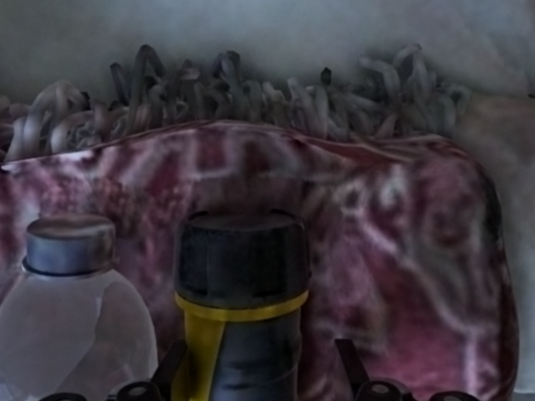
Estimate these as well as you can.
Query: What's the distance between the gripper's fingertips and the point at (532,373), in inches?
Result: 5.6 inches.
